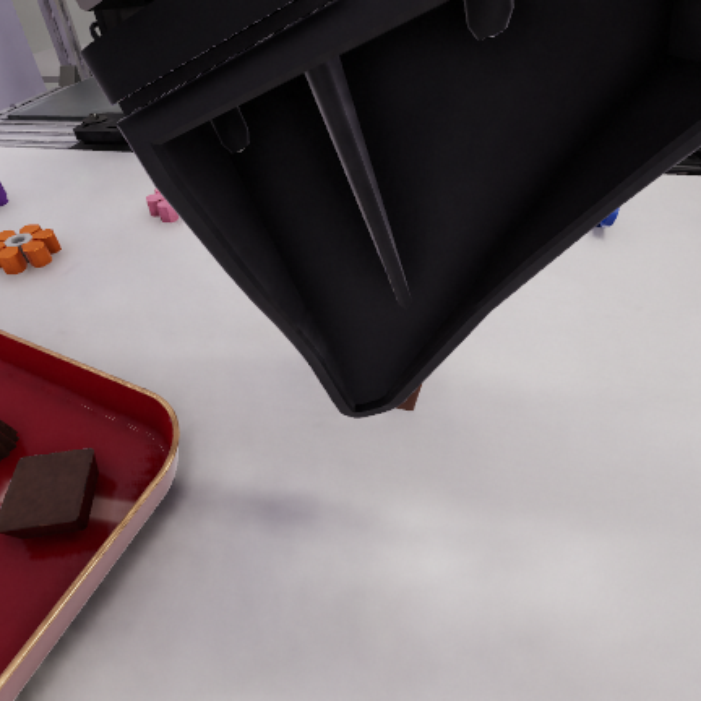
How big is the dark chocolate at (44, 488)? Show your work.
Real span ≈ 3.0 cm
Edges: (39, 454), (51, 535)
Span in pixels = √((51 - 39)² + (535 - 454)²) = 82 px
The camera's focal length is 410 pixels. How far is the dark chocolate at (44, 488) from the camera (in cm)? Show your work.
Distance from the camera = focal length × real span / span in pixels = 410 × 3.0 / 82 = 15.0 cm
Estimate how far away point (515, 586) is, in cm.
13.5
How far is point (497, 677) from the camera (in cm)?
11.9
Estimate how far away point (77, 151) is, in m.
0.45
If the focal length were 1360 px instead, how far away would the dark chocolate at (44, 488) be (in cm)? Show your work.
Distance from the camera = focal length × real span / span in pixels = 1360 × 3.0 / 82 = 49.8 cm
